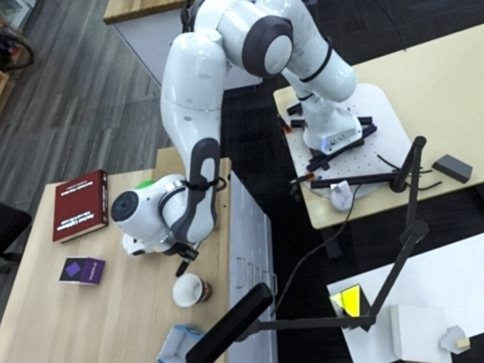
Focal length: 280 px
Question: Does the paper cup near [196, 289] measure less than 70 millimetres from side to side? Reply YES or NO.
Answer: NO.

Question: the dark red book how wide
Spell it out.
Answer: Two hundred fourteen millimetres.

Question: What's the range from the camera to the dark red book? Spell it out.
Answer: One thousand fifty-four millimetres.

